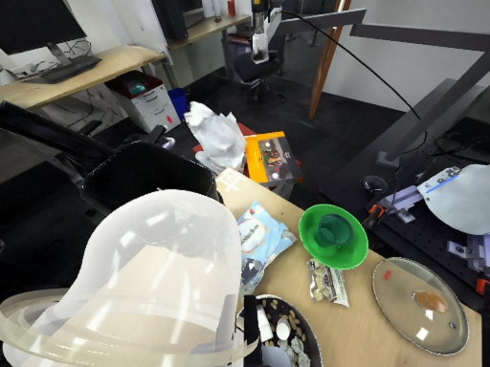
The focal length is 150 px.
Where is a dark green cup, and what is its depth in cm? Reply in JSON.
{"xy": [324, 232], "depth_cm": 43.2}
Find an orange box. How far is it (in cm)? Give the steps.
Position in the image: (262, 157)
Endpoints: (247, 162), (293, 156)
Apparent size = √((293 - 247)² + (162 - 156)²) = 46 px
Actual size ≈ 25.3 cm
Distance from the camera = focal length × actual size / apparent size = 150 × 25.3 / 46 = 82.5 cm
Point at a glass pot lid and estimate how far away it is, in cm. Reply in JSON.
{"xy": [434, 330], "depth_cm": 30.0}
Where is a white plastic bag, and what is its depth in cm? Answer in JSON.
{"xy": [224, 136], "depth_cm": 68.1}
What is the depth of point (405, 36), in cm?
37.6
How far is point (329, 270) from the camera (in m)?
0.37
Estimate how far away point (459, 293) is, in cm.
36.5
